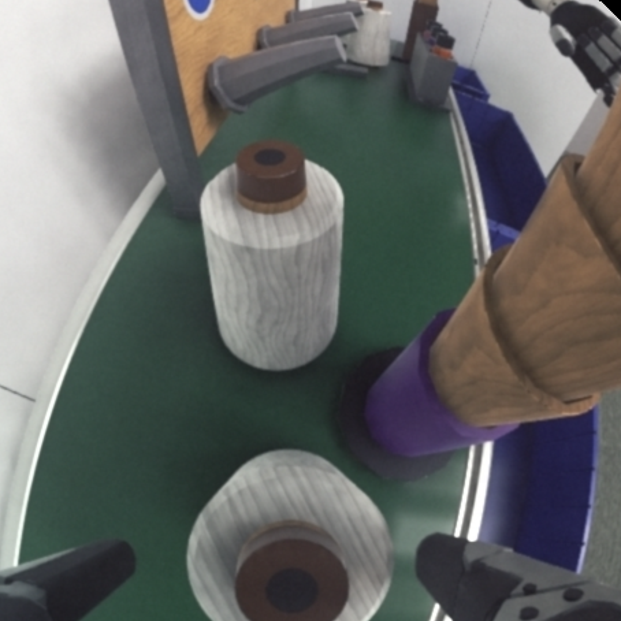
### From the viewpoint of this shot, is the hollow tapered cylinder at x=554, y=341 under 30 mm away? Yes or no?
no

### From the viewpoint of this shot, is the whitish cylinder at x=283, y=564 under 20 mm away? Yes or no?
no

### From the viewpoint of this shot, is the wooden peg board at x=193, y=17 under 300 mm away? Yes or no?
yes

### From the viewpoint of this shot, is point x=286, y=345 under 200 mm away? Yes or no?
yes

### From the viewpoint of this shot, is point x=15, y=365 under 100 mm away? Yes or no?
no

### From the viewpoint of this shot, is point x=67, y=576 under 20 mm away? Yes or no?
no

### In this picture, how far from the camera is point x=499, y=458?
It's roughly 355 mm from the lens.

